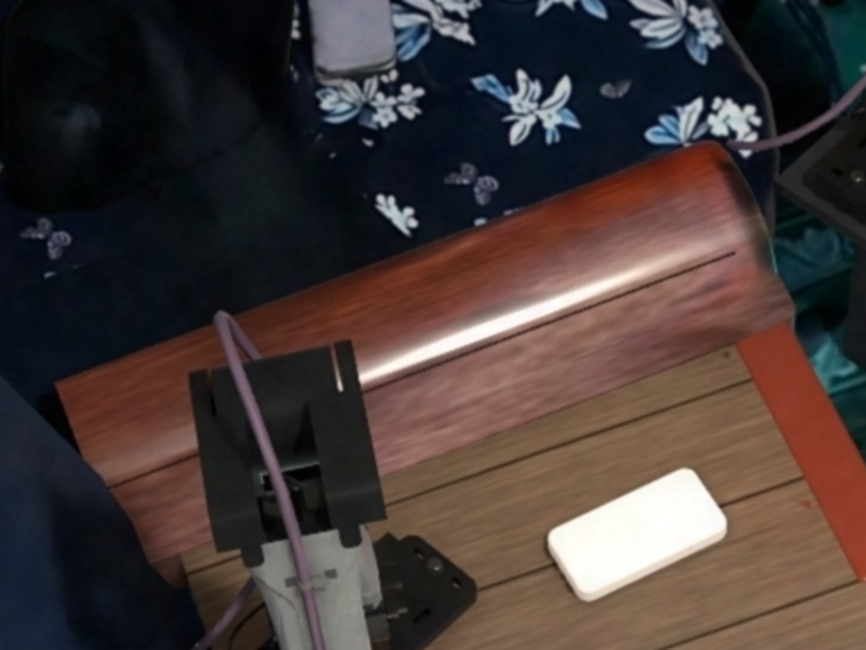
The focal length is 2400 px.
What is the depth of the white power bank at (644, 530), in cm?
170.6
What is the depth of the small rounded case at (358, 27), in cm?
190.8
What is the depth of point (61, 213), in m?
1.879
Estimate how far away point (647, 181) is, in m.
1.777
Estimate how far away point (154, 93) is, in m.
1.853
